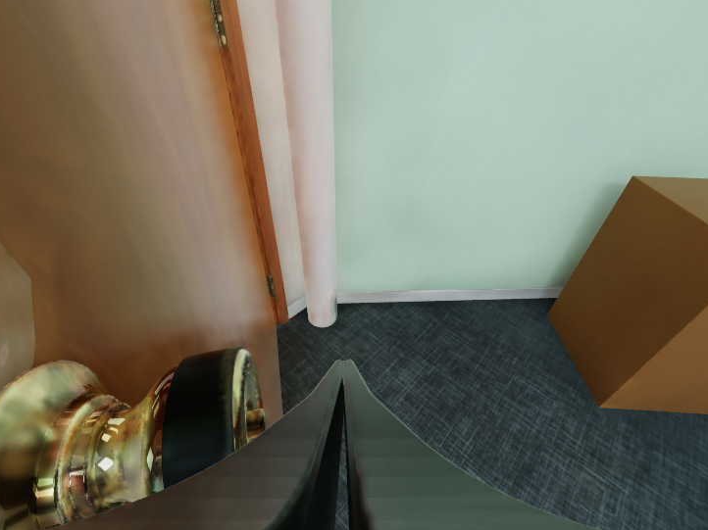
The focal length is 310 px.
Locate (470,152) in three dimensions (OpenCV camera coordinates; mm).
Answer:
(377, -367, 1023)

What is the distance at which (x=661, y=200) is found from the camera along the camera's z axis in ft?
2.91

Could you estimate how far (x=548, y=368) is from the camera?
1188 millimetres

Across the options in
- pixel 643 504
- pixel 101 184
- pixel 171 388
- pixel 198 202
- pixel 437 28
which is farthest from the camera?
pixel 643 504

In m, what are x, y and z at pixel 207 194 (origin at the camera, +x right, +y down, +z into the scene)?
(-0.176, -0.084, 0.373)

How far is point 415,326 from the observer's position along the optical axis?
1.33 meters

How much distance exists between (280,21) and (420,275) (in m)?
0.99

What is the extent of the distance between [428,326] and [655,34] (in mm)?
1121

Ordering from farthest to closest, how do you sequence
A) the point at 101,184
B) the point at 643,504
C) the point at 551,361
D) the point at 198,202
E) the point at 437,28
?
the point at 551,361 > the point at 643,504 > the point at 437,28 > the point at 198,202 > the point at 101,184

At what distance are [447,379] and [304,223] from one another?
2.480 ft

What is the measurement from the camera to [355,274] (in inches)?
52.22

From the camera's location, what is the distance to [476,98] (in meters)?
0.92

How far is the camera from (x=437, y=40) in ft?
2.71

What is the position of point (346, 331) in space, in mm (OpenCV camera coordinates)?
(-32, 277, 1301)

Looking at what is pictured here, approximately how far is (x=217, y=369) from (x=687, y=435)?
1526mm

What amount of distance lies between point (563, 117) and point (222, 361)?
121.1 cm

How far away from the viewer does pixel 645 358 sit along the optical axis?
0.91 metres

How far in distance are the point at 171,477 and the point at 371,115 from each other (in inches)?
39.05

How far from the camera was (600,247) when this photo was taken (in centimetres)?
110.3

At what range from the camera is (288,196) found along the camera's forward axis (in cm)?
105.0

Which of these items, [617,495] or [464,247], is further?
[464,247]

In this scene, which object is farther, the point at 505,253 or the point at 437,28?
the point at 505,253
